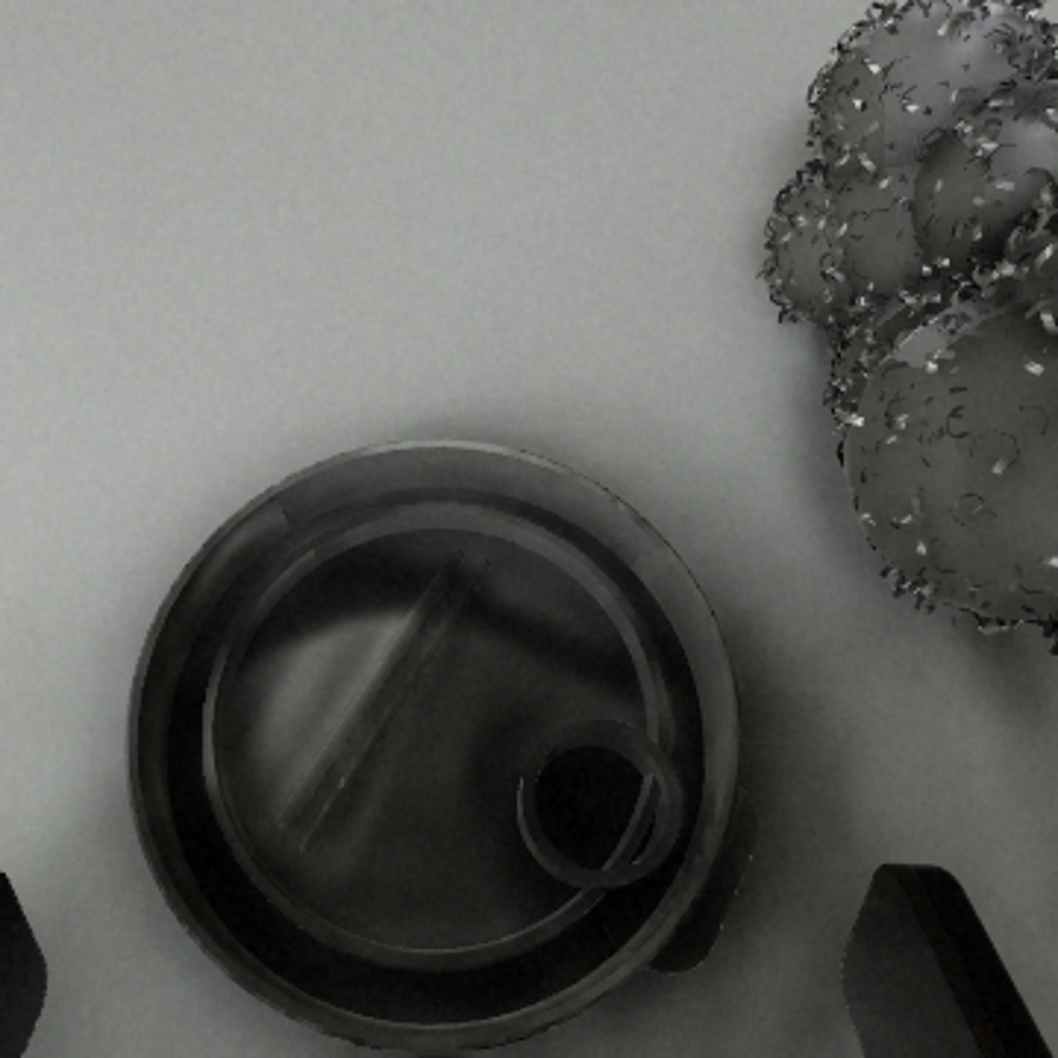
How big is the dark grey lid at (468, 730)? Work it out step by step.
True size ≈ 8.2 cm
Edges: (147, 860), (722, 629)
Size in the image = √((722 - 147)² + (860 - 629)²) = 620 px
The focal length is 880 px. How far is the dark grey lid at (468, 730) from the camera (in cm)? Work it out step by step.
Depth = focal length × true size / size in the image = 880 × 8.2 / 620 = 11.6 cm
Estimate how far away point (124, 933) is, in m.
0.120
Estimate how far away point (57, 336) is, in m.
0.164
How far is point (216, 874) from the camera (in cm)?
11.8
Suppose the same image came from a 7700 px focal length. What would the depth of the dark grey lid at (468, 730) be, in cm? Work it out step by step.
Depth = focal length × true size / size in the image = 7700 × 8.2 / 620 = 101.8 cm
